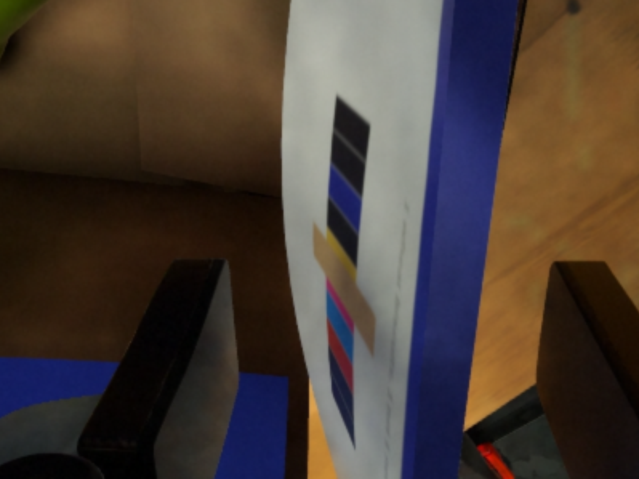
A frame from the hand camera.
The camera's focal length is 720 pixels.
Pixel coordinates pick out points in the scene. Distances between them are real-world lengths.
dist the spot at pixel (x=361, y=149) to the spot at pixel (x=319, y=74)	2.0cm
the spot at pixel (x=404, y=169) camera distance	7.9cm
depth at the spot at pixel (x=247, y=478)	14.7cm
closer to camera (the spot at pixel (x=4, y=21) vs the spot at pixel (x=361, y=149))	the spot at pixel (x=361, y=149)
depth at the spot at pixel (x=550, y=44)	28.4cm
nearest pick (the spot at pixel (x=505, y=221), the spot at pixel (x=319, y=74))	the spot at pixel (x=319, y=74)
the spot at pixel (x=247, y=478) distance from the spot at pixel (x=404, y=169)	9.1cm
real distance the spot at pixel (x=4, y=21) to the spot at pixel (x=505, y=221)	21.3cm
